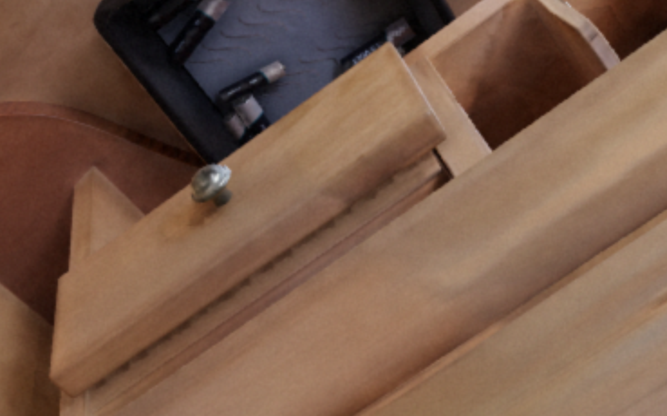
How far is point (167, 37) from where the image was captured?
644 millimetres

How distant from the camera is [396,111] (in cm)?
45.1

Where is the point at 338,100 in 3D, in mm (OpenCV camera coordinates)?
(3, -51, 491)

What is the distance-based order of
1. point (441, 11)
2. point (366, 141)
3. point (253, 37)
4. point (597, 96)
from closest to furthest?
1. point (597, 96)
2. point (366, 141)
3. point (441, 11)
4. point (253, 37)

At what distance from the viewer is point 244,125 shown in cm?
67.6

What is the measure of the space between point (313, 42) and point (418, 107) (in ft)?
0.764

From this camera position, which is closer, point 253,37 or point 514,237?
point 514,237

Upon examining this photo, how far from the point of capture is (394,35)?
2.142 ft

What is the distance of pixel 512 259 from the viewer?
0.308m

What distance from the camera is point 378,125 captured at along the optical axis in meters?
0.451

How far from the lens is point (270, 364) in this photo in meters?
0.323

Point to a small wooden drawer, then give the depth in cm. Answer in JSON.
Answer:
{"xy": [181, 236], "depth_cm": 48.9}

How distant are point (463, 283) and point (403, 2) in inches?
14.92

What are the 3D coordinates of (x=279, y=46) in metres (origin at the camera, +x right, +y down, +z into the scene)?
(-0.034, -0.102, 0.659)

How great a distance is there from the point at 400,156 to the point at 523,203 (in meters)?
0.141

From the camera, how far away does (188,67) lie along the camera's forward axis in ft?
2.153

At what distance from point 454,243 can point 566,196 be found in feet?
0.119

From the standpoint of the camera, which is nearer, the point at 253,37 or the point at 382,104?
the point at 382,104
